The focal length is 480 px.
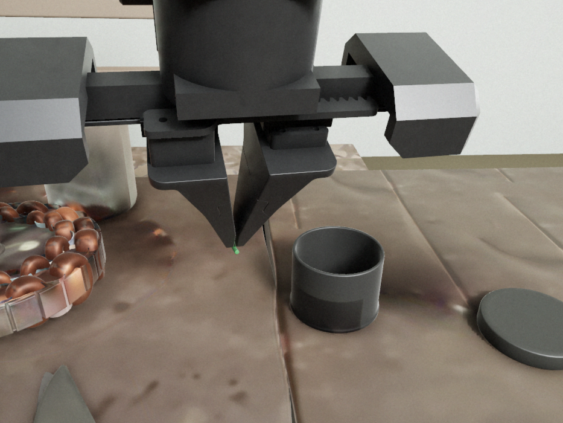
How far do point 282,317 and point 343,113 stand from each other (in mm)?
167

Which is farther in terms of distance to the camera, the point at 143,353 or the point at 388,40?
the point at 143,353

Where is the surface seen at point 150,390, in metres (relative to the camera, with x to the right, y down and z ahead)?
(-0.072, 0.098, 0.261)

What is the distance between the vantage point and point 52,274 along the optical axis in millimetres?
276

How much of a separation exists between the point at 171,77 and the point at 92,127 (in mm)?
239

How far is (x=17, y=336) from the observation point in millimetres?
293

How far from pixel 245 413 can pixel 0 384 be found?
0.448ft

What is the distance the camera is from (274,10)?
5.50 inches

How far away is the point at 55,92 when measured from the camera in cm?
15.3

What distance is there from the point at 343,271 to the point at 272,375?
0.100m

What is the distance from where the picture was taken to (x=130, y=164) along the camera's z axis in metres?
0.422

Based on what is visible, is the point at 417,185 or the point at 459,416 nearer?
the point at 459,416

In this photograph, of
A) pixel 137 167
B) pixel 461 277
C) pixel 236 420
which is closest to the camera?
pixel 236 420

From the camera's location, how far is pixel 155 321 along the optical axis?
0.309 meters

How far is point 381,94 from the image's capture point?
186 mm

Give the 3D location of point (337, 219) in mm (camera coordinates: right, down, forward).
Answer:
(50, 7, 426)

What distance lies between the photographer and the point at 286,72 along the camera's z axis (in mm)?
157

